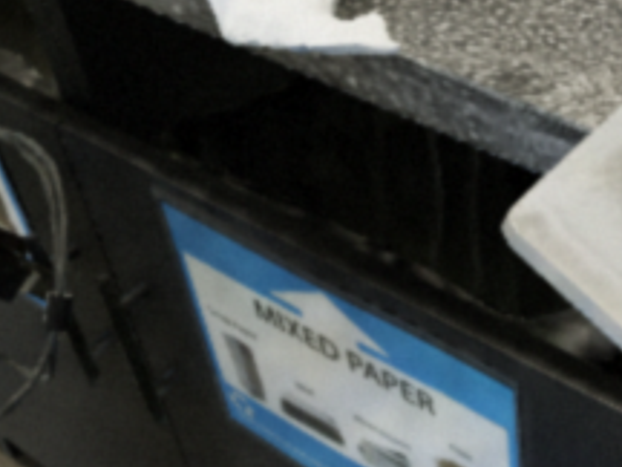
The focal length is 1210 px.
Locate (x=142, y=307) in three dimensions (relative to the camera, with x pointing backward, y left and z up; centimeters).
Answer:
(-93.7, 12.3, -5.6)

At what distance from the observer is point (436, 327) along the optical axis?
0.659 meters

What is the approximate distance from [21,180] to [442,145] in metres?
0.339

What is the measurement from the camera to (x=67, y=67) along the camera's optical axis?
0.837 metres

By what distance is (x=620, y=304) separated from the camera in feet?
1.067

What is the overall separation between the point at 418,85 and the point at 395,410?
0.910 feet

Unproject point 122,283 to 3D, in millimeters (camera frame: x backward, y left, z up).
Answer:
(-937, 137, -39)

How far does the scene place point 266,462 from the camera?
3.121 ft

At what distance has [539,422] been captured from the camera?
640 mm

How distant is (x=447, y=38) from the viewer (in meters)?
0.529

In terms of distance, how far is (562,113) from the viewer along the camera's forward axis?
477mm

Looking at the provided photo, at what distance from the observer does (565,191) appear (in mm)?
343

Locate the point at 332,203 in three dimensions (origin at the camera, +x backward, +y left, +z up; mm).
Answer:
(-964, -19, 23)

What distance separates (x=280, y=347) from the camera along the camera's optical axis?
2.638ft
